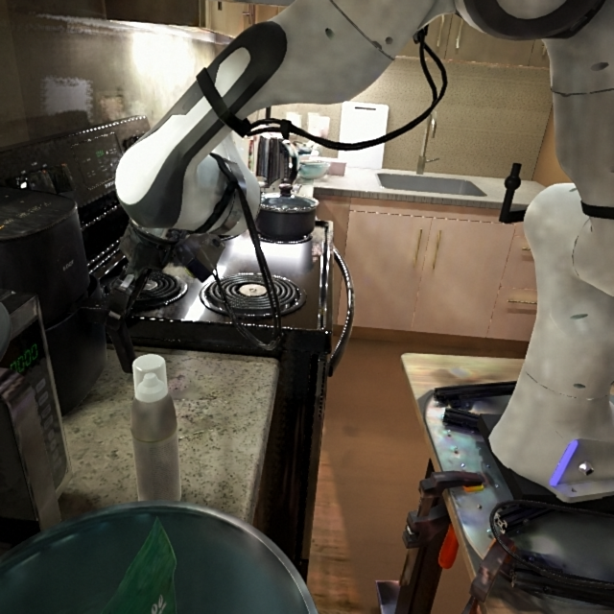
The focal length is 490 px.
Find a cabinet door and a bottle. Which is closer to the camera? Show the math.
Cabinet door: at (393, 247), depth ≈ 248.2 cm
Bottle: at (153, 411), depth ≈ 53.9 cm
Comparison: 53.9 < 248.2
Answer: bottle
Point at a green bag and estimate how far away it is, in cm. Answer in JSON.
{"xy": [145, 583], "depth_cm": 34.9}
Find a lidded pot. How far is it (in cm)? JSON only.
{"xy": [278, 200], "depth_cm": 138.4}
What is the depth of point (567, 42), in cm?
45.6
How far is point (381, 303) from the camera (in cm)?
262.1
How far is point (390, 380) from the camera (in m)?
2.453
